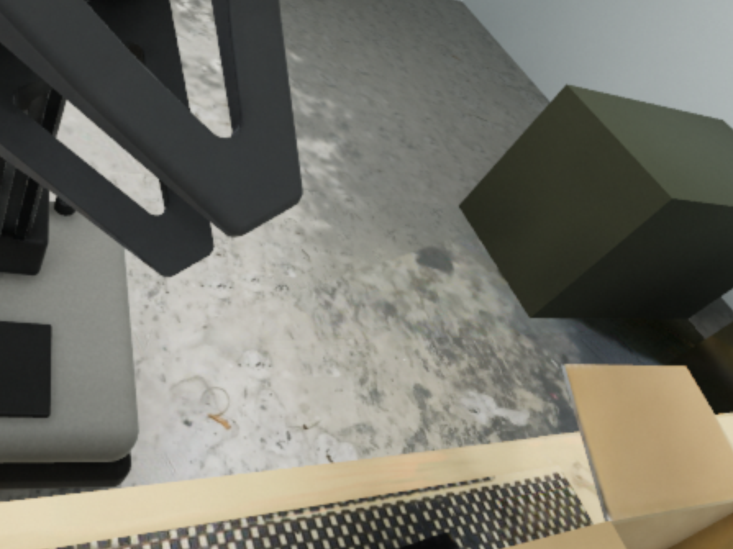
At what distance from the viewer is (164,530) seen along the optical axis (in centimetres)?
27.4

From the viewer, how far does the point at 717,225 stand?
1889 millimetres

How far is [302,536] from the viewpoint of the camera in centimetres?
30.9

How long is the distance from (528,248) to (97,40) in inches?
76.40

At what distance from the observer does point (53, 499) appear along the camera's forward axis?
257 mm

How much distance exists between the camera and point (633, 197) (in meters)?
1.74

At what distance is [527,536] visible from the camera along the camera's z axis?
382mm

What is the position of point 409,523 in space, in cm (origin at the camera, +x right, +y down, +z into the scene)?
(1.4, 11.9, 34.6)

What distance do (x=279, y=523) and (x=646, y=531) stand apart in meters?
0.15

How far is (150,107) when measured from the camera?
93 millimetres

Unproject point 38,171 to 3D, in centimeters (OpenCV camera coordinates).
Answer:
(-7.9, -2.4, 14.2)

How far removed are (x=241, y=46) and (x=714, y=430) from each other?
0.29 metres

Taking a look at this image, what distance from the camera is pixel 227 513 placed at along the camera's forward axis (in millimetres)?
298

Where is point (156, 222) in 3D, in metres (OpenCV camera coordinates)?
(-0.052, -0.013, 0.153)

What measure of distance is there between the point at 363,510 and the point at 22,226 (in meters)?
0.76

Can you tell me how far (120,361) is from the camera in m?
0.97

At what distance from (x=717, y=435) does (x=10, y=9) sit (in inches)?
12.81
